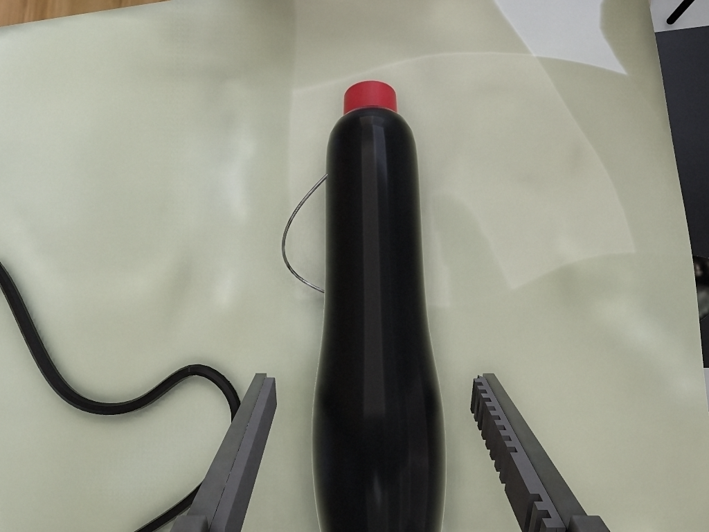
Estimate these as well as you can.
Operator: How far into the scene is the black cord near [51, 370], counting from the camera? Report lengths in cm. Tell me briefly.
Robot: I'd say 17.8 cm.
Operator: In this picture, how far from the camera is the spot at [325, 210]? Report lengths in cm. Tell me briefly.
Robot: Roughly 14.9 cm from the viewpoint.
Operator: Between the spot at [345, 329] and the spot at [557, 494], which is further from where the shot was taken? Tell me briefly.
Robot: The spot at [345, 329] is further.
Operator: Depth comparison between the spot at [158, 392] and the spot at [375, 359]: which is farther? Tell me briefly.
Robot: The spot at [158, 392] lies farther out.
